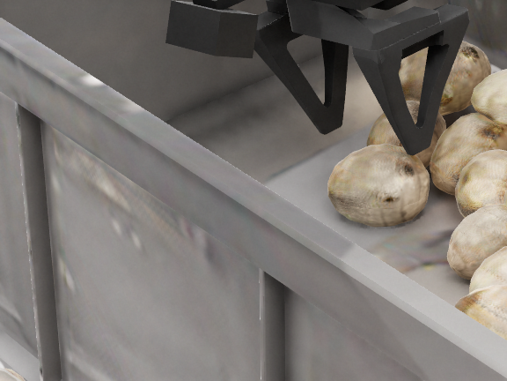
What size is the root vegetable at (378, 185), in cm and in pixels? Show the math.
True size ≈ 5.6 cm
Edges: (327, 185), (429, 185)
Size in the image = 429 - 327 = 102 px
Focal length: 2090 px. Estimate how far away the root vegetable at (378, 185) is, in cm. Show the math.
Distance from the camera = focal length * true size / size in the image = 2090 * 5.6 / 102 = 114.7 cm
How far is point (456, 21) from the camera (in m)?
1.090
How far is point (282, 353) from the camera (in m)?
0.819
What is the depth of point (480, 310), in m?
1.028
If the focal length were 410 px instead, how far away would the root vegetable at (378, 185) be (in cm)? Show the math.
Distance from the camera = focal length * true size / size in the image = 410 * 5.6 / 102 = 22.5 cm
